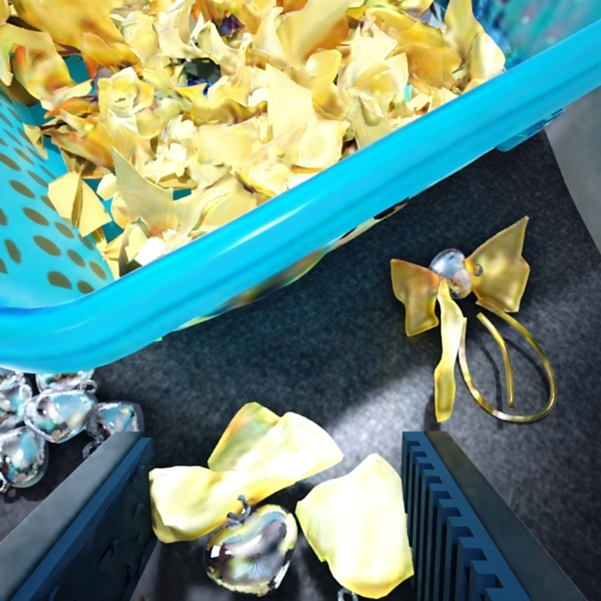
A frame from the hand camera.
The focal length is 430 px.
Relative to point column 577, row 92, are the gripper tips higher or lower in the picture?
lower
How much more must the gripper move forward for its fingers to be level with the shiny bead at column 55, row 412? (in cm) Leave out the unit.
2.8
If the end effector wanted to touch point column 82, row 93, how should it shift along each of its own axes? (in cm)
7.2 left, 9.9 up, 8.0 forward
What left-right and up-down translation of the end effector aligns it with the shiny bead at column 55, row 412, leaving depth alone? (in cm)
6.0 left, 0.4 up
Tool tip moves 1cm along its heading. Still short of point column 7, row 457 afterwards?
yes
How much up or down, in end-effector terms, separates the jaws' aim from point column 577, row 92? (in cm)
7.8 up
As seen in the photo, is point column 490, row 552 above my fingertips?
no
